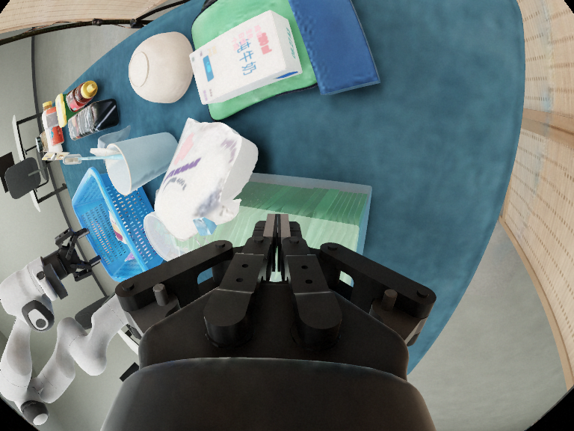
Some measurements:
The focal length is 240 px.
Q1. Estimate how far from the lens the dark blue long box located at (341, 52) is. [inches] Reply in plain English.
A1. The distance from the camera to the dark blue long box located at (341, 52) is 6.8in.

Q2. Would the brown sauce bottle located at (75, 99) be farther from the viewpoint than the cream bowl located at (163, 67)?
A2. Yes.

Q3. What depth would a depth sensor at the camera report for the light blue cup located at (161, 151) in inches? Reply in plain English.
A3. The picture puts the light blue cup located at (161, 151) at a depth of 12.6in.

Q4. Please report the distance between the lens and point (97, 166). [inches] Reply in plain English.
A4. The distance between the camera and point (97, 166) comes out to 20.9in.

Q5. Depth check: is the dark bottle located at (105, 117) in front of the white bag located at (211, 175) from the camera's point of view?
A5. No.

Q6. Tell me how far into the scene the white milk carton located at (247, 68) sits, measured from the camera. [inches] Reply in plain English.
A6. The white milk carton located at (247, 68) appears at a camera distance of 7.9in.

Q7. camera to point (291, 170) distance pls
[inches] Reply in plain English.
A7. In this image, the depth of point (291, 170) is roughly 11.6in.

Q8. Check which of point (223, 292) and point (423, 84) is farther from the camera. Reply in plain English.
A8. Of point (223, 292) and point (423, 84), the one with the larger depth is point (423, 84).

